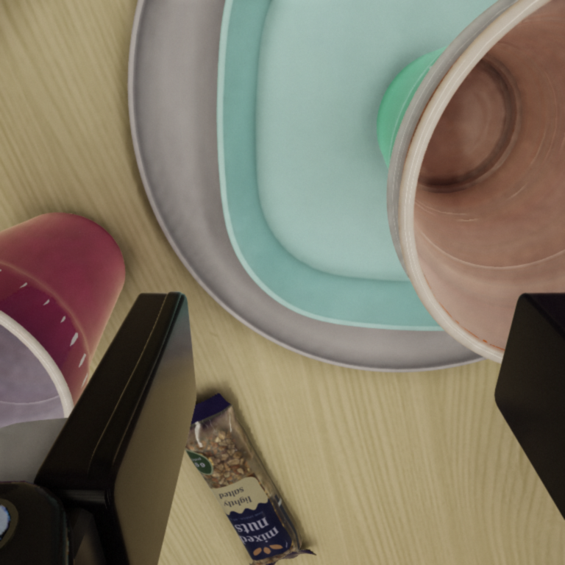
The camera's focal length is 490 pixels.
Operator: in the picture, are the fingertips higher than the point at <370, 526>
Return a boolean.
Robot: True.
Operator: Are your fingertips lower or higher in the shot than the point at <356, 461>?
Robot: The fingertips are higher in the shot.
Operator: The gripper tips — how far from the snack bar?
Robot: Approximately 0.26 metres.
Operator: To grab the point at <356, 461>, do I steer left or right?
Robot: From what I can see, right.
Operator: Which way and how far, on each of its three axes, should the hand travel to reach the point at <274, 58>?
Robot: About 0.01 metres to the left, 0.04 metres up and 0.16 metres forward.
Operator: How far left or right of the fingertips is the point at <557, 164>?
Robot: That's 0.09 metres to the right.
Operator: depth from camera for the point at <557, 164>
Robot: 0.18 metres, roughly.
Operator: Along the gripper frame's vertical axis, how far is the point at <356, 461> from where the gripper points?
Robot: Estimate: 0.21 metres down.
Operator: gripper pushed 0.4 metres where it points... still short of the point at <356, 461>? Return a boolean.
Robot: false
